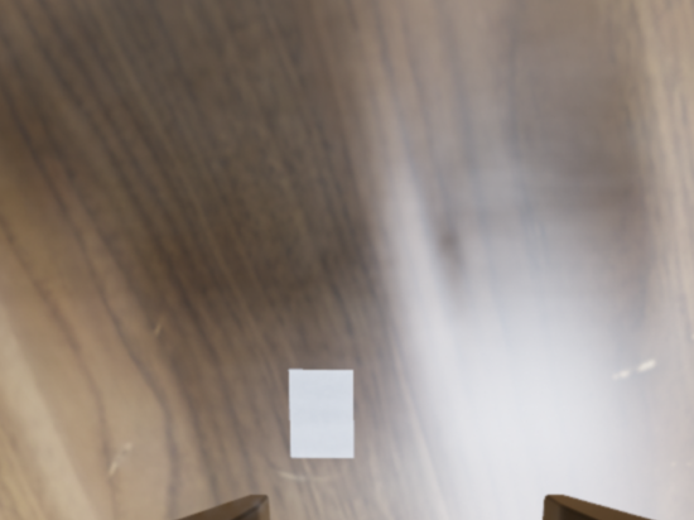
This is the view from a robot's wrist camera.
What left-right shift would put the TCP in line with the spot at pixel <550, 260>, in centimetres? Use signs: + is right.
4.4
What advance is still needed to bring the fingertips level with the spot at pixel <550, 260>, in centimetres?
7.0
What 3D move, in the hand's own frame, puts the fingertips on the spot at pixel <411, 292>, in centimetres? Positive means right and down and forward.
(0.4, -3.1, 7.0)
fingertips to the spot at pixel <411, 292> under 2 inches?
No.
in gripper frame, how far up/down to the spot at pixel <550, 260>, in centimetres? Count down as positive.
-4.0
